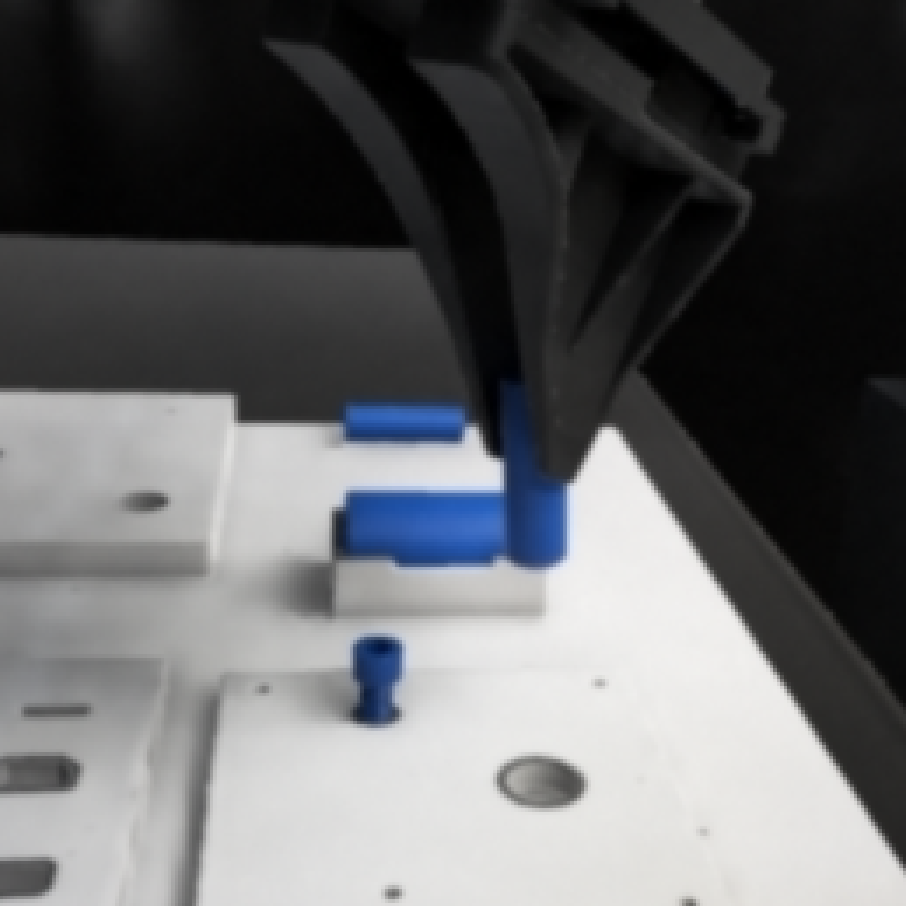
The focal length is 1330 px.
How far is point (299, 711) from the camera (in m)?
0.338
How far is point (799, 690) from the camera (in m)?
0.394
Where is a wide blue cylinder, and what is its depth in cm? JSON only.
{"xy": [379, 522], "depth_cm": 40.4}
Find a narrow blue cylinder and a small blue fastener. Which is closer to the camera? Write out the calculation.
Narrow blue cylinder: at (404, 418), depth ≈ 55.1 cm
Small blue fastener: at (383, 659), depth ≈ 32.8 cm
Comparison: 32.8 < 55.1
Closer to the camera: small blue fastener
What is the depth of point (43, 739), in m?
0.318
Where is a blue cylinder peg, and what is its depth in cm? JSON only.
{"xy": [522, 526], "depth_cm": 32.4}
